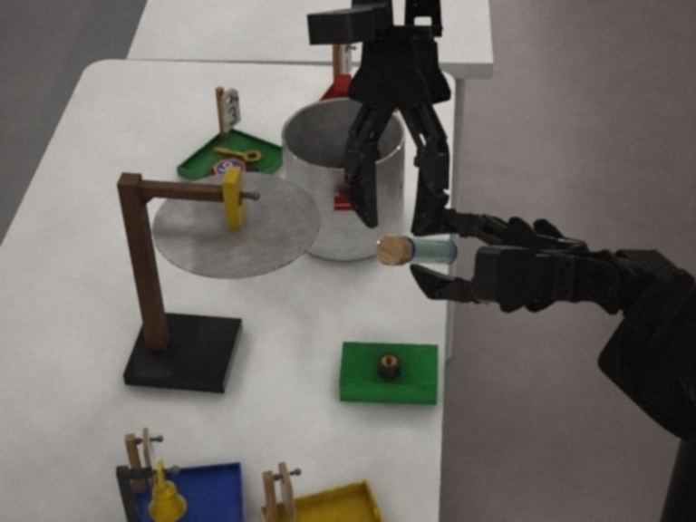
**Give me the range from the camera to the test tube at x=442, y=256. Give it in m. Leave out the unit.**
1.24

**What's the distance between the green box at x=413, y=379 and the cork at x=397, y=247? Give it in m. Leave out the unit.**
0.23

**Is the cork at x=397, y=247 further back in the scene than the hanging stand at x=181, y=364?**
no

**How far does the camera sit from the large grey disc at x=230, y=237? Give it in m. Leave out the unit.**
1.25

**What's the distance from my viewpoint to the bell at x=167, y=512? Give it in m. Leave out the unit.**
1.16

